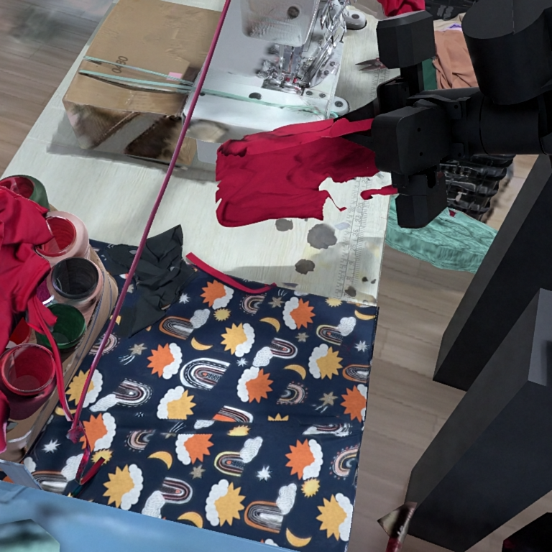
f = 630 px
Checking: how far is the point at (x=353, y=392) from my camera right now?
1) 0.233m
2) 1.255m
3) 0.408m
4) 0.716m
Answer: 4
Estimate the camera's range to the black fabric scraps at (x=157, y=291).
1) 1.462m
2) 2.776m
3) 0.406m
4) 0.770m
Answer: 4
Distance from camera to the point at (x=515, y=432) minus distance to the point at (x=348, y=387): what is it?
1) 0.064m
2) 0.126m
Answer: 2
between the point at (x=9, y=387) and the point at (x=215, y=292) which is further from camera
1) the point at (x=9, y=387)
2) the point at (x=215, y=292)
Answer: 2
How far away from the viewer does the red fabric garment at (x=291, y=152) sit?
1) 1.318m
2) 0.665m
Answer: 2
At what distance from the camera does the point at (x=292, y=29) appear?
1) 0.758m
2) 0.387m
3) 1.485m
Answer: 1
